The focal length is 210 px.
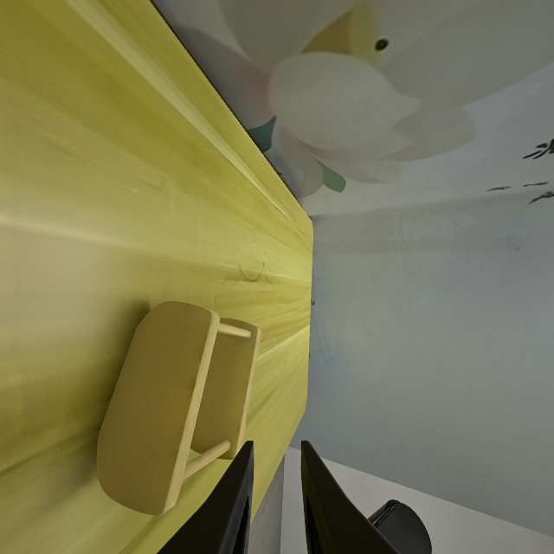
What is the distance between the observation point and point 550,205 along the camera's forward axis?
0.489 meters

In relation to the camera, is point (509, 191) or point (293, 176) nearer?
point (293, 176)

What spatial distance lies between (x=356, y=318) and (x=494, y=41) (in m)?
0.588

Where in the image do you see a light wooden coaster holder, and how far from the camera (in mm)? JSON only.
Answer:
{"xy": [213, 367], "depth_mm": 197}

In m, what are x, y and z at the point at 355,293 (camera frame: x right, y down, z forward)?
(0.249, 0.051, 0.673)

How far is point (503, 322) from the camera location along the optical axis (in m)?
0.532

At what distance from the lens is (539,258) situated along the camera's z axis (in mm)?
514

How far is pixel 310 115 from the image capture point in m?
0.269

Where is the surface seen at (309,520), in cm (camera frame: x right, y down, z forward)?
(1.0, 7.6, 6.6)

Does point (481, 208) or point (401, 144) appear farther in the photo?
point (481, 208)

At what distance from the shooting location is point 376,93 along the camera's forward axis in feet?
0.773

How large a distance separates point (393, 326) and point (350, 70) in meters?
0.605

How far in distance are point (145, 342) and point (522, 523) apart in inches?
35.85

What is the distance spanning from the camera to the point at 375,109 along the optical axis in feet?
0.840

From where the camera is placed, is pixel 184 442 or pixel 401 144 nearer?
pixel 184 442

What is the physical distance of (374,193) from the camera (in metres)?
0.475

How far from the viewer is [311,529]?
2.54 inches

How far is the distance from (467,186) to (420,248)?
0.207 m
